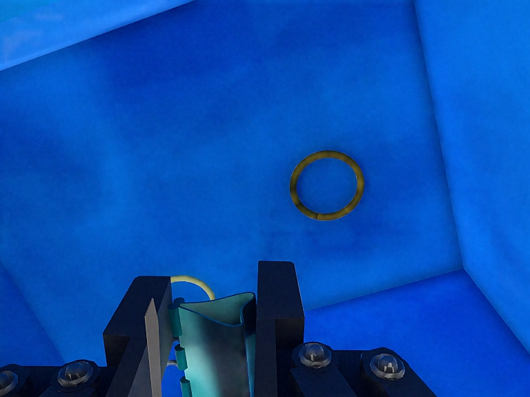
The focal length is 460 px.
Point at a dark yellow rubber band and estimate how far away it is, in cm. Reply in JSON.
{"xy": [346, 158], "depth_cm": 12.3}
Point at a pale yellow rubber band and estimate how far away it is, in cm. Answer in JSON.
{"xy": [197, 280], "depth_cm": 13.9}
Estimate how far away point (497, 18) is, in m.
0.073
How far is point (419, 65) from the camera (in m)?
0.116
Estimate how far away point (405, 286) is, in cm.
14.1
